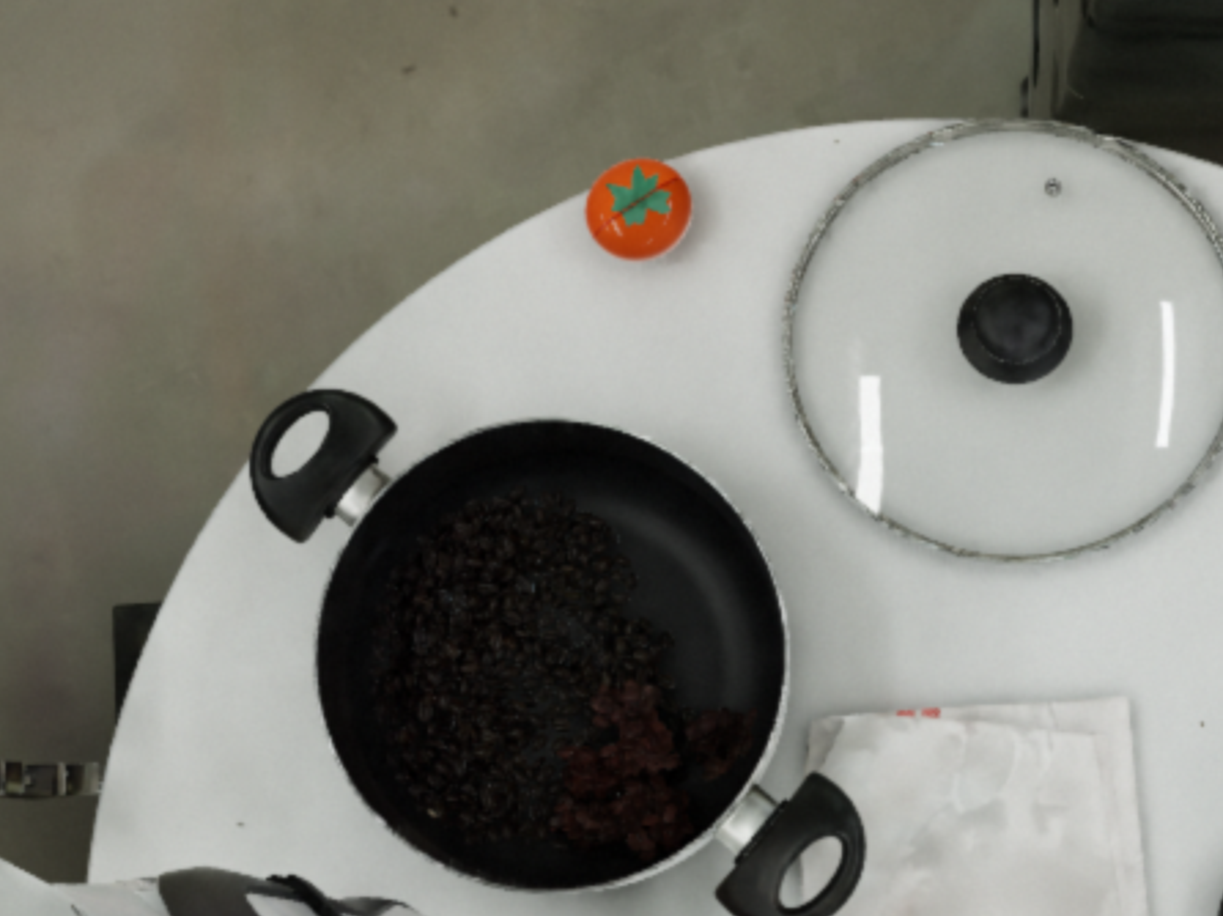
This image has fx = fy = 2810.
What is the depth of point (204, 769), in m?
1.563
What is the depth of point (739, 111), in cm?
233.6
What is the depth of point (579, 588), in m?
1.537
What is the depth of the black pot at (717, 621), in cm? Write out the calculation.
Real size ≈ 25.4 cm
Opposite edges: (521, 891), (595, 419)
Apparent size = √((595 - 521)² + (891 - 419)²) = 478 px
Depth = focal length × real size / apparent size = 2810 × 25.4 / 478 = 149.3 cm
